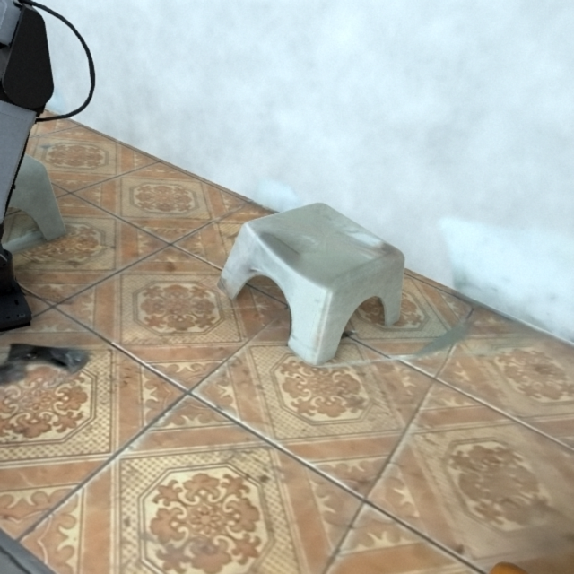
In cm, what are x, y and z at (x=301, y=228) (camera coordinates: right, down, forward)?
(2.8, -10.9, 101.9)

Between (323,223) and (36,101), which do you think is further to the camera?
(323,223)

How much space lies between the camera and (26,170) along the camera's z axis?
1019mm

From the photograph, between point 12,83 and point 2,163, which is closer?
point 12,83

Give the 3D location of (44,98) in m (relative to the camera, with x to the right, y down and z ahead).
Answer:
(-0.334, -0.260, 0.753)

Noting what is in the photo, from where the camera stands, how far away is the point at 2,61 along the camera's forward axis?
73.6 cm

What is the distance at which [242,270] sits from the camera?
1.02 m

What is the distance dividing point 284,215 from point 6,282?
1.632ft

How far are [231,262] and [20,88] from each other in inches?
17.83

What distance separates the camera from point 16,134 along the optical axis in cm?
77.8

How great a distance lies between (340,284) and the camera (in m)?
0.90

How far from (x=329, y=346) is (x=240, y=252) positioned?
24.1 cm

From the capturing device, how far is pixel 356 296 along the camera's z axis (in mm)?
946

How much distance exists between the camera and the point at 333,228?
1.04 metres

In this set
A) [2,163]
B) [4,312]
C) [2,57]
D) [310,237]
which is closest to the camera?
[2,57]

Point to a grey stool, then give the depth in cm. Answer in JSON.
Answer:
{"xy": [324, 259], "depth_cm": 94.0}

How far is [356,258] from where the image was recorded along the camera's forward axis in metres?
0.96

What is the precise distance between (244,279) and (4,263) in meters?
0.40
